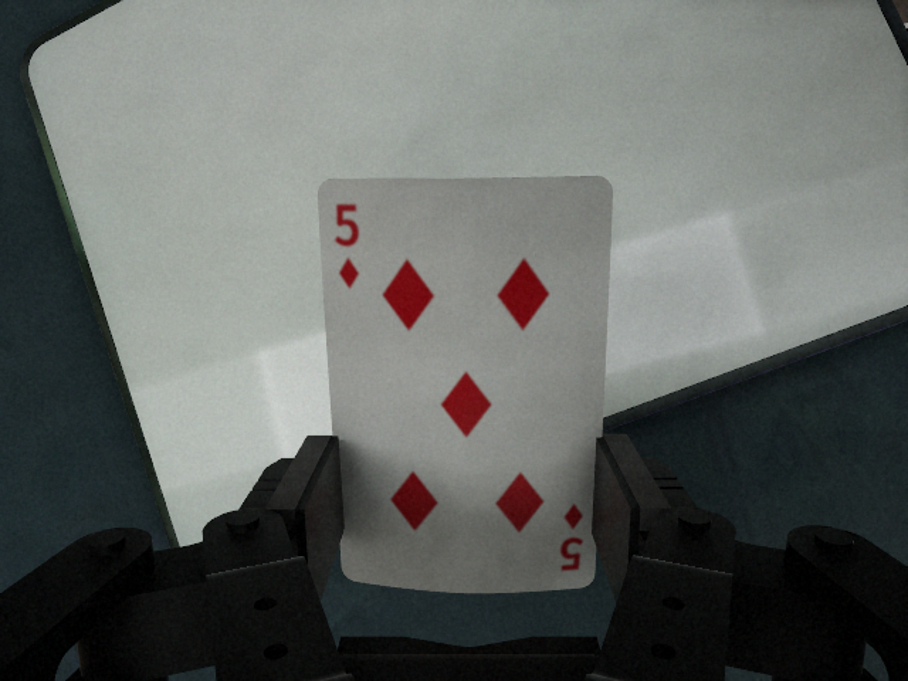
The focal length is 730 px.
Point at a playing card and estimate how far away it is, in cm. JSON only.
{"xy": [457, 266], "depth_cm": 13.7}
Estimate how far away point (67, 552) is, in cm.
10.5
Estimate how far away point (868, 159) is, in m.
0.236
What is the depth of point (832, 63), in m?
0.239
